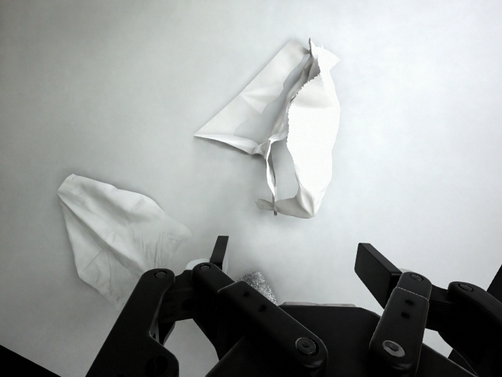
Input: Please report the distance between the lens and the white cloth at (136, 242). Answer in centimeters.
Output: 37.4
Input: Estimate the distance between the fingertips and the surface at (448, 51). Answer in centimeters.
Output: 25.9
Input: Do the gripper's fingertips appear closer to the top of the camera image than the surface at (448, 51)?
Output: no
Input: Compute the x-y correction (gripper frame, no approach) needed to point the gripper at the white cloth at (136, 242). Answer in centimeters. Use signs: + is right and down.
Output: [-21.0, 9.1]
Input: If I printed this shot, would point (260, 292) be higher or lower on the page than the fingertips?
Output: lower
